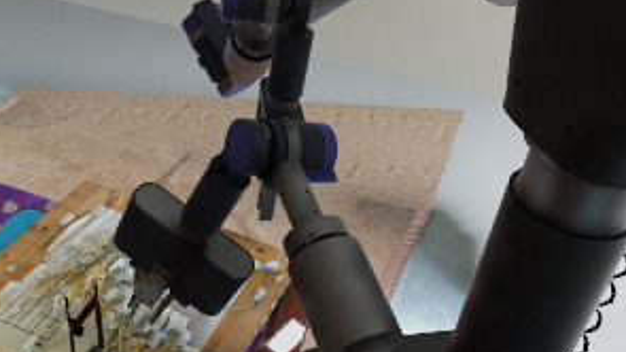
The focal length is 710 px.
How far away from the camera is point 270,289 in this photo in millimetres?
1049

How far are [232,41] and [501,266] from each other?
0.464m

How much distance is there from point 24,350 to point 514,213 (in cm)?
64.6

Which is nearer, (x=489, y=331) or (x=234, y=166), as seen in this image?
(x=234, y=166)

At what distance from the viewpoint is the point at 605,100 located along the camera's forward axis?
2.410 feet

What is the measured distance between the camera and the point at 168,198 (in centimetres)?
79.6

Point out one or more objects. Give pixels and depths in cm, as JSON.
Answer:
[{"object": "rectangular sheet", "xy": [18, 327], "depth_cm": 91.5}]

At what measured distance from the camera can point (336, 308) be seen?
59.1cm

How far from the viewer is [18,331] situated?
0.910 metres

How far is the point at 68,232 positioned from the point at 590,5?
785mm

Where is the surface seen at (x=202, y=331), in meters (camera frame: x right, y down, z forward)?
(-0.152, 0.214, 0.961)

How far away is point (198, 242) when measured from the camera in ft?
2.534

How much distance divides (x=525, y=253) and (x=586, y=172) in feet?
0.552

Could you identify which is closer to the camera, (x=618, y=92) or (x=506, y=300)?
(x=618, y=92)

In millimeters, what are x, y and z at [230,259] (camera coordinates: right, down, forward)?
(-93, 93, 783)

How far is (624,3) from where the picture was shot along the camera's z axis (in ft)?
2.280

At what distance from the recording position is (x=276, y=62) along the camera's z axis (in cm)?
86.9

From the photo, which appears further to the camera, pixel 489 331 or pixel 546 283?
pixel 489 331
